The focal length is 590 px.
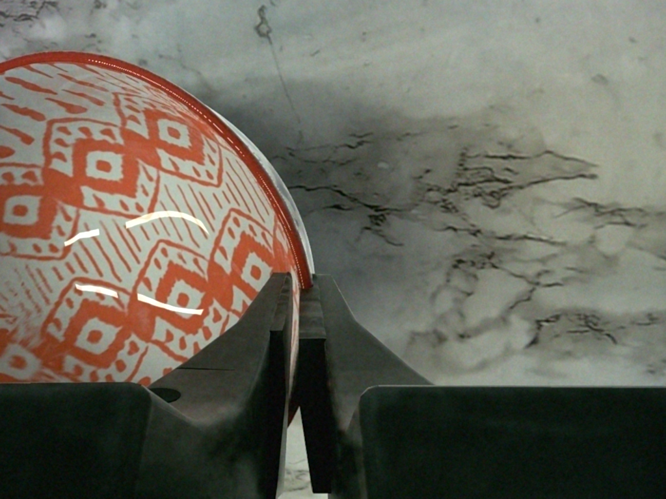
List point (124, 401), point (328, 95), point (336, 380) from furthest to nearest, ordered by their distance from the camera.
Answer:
point (328, 95), point (336, 380), point (124, 401)

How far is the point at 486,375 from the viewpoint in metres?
0.201

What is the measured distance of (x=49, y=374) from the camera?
0.184 metres

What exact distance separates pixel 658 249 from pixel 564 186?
0.107 ft

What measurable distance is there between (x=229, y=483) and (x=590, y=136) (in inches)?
5.83

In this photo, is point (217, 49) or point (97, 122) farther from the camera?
point (217, 49)

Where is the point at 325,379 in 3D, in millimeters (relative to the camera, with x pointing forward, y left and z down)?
(99, 1, 22)

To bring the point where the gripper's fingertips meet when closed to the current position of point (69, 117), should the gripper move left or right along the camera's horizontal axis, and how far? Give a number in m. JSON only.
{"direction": "left", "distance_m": 0.067}

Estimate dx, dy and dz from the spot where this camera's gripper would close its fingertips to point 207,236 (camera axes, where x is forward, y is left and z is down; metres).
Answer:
(0.044, 0.033, -0.008)

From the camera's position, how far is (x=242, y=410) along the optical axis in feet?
0.234

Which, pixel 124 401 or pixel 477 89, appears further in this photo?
pixel 477 89

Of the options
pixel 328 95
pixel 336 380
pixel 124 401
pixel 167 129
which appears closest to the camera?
pixel 124 401

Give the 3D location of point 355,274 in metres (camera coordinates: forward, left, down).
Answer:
(0.203, -0.008, 0.009)

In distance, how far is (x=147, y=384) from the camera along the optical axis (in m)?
0.190

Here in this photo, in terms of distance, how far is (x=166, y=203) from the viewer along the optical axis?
18.7cm

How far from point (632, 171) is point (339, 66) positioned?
9.2 cm

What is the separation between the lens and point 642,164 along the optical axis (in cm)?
16.8

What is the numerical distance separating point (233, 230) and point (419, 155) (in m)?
0.062

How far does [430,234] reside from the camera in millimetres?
192

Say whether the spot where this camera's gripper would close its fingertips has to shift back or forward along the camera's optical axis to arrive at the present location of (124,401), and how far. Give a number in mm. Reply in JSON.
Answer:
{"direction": "back", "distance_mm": 109}

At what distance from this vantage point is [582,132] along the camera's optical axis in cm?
17.0

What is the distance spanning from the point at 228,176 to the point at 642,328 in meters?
0.134

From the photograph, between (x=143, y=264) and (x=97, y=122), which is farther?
(x=143, y=264)

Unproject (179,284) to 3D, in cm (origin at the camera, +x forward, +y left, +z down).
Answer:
(19.4, 5.0, 1.2)

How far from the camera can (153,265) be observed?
19.5cm

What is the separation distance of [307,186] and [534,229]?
0.243ft

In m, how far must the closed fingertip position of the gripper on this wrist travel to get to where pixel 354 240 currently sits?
0.059
